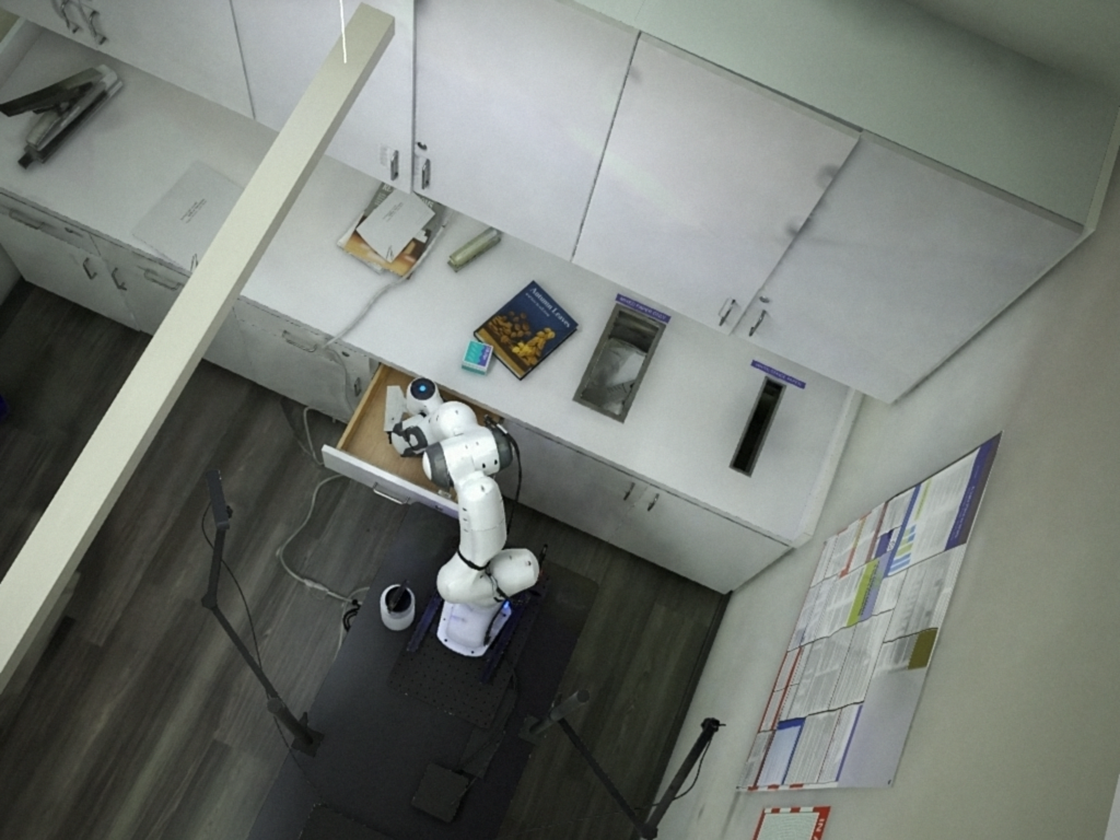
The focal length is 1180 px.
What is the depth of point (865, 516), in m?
2.805
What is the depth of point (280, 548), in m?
4.026
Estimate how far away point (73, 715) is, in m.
3.766
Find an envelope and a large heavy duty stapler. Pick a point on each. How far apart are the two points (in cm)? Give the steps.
Envelope: pixel (396, 219), depth ≈ 349.4 cm
Large heavy duty stapler: pixel (90, 86), depth ≈ 344.5 cm
Difference in the image plane ≈ 96.6 cm
Depth difference = 349.4 - 344.5 = 4.9 cm
Distance = √(difference in the image plane² + depth difference²) = √(96.6² + 4.9²) = 96.7 cm
